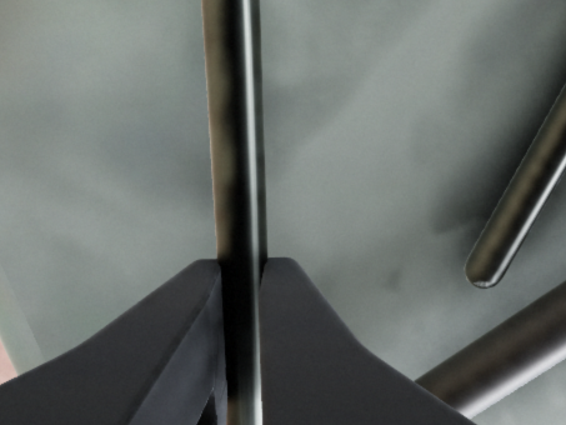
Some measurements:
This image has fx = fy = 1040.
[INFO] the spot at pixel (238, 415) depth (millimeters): 111
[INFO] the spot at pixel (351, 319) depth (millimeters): 154
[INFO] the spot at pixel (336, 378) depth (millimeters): 66
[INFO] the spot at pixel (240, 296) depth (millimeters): 103
